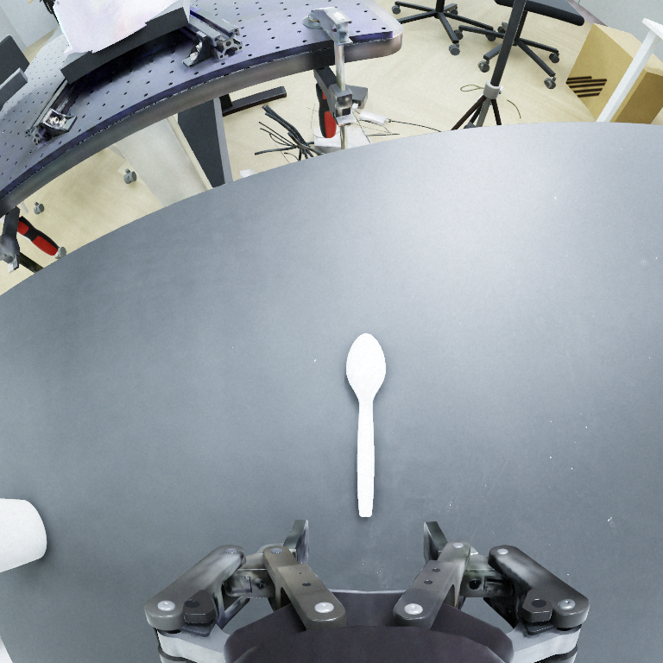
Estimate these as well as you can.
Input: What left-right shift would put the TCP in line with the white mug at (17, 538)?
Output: Approximately 338 millimetres left.
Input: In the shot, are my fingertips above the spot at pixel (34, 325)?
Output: No.
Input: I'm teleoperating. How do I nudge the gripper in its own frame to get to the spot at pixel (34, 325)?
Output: Measured from the fingertips in the gripper frame, the spot at pixel (34, 325) lies 394 millimetres left, 135 millimetres up and 102 millimetres forward.
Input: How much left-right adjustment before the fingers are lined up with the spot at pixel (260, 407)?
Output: Roughly 86 millimetres left.
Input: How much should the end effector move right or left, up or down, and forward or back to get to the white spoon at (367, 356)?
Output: Shift 0 millimetres left, 106 millimetres up and 86 millimetres forward.
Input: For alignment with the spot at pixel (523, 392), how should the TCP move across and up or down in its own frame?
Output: To center the spot at pixel (523, 392) on the tool axis, the gripper moves 131 millimetres right and 75 millimetres up.
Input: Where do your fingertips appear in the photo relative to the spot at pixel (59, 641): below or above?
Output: In the photo, the fingertips are above the spot at pixel (59, 641).
